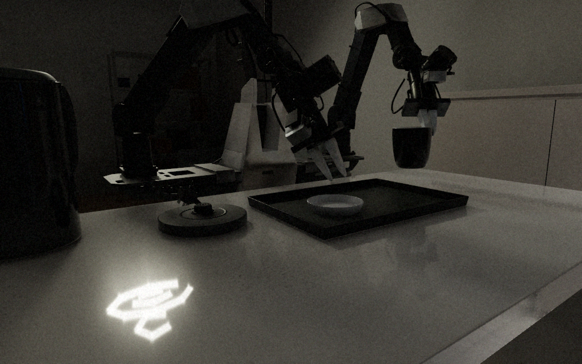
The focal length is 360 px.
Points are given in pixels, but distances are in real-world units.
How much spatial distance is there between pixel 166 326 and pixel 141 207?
0.44 meters

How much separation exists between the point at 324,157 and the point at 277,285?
91.5 cm

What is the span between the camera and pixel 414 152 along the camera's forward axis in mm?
829

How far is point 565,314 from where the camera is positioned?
83.1 cm

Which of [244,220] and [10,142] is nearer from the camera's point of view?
[10,142]

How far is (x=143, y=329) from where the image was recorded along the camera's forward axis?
0.975ft

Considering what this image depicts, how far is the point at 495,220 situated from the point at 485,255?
0.17 meters

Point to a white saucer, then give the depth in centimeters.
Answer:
[341, 205], 66.4 centimeters

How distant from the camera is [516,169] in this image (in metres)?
1.82

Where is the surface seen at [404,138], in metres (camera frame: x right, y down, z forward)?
(0.264, -0.101, 0.830)

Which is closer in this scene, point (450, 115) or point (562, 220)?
point (562, 220)

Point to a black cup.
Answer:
(416, 139)

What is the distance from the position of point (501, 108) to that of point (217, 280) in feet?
6.33

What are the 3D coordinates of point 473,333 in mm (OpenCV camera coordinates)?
(151, 125, 296)

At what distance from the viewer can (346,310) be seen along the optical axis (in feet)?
1.06

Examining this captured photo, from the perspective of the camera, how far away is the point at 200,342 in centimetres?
28.0

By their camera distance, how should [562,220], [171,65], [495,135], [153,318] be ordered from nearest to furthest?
1. [153,318]
2. [562,220]
3. [171,65]
4. [495,135]

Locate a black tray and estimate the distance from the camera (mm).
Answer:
(384,204), 685 mm

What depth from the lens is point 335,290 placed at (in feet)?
1.19

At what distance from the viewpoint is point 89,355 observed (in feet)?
0.87
